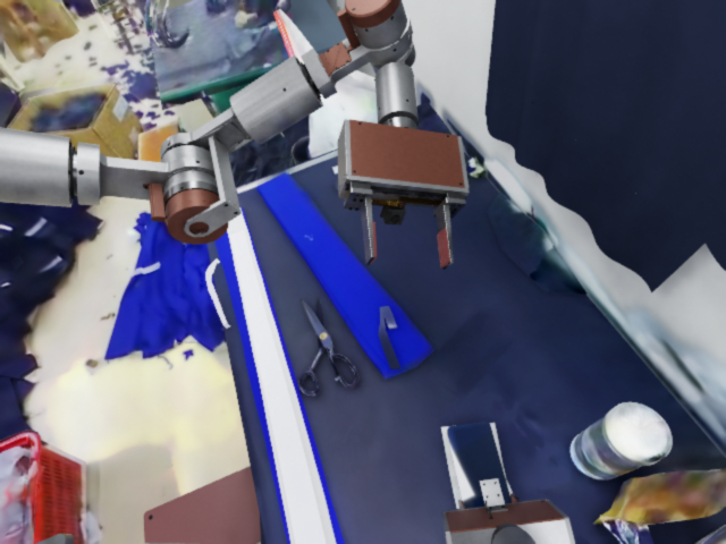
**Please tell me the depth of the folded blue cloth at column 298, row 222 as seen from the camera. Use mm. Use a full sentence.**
The camera is separated from the folded blue cloth at column 298, row 222 by 1105 millimetres.

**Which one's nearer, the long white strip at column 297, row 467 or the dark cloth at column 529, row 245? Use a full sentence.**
The nearer to the camera, of the long white strip at column 297, row 467 and the dark cloth at column 529, row 245, is the long white strip.

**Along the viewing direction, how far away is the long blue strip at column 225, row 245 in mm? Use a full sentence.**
The long blue strip at column 225, row 245 sits 1114 millimetres from the camera.

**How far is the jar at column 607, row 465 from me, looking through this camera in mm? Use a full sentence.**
The camera is separated from the jar at column 607, row 465 by 608 millimetres.

